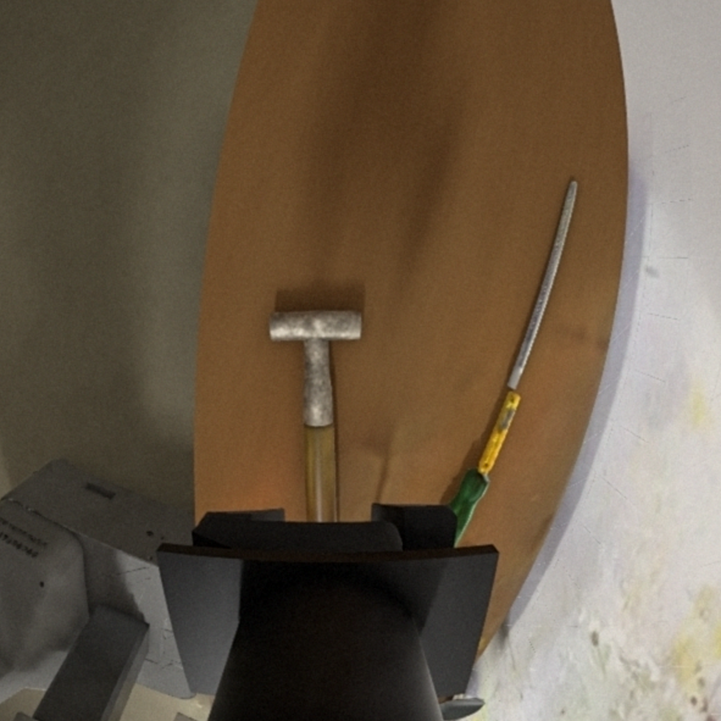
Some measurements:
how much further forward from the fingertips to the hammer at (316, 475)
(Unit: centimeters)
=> 8.0
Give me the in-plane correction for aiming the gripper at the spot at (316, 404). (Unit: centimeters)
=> 0.8 left, 5.2 up
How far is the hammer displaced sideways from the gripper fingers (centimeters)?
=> 0.9 left
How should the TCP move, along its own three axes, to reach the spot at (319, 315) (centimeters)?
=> 0.6 left, 11.3 up, 6.5 forward
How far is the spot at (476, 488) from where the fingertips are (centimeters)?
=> 14.3
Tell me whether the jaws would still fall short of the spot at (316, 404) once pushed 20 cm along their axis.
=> Nope.
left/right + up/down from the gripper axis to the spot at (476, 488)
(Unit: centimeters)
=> 11.7 right, 1.7 down
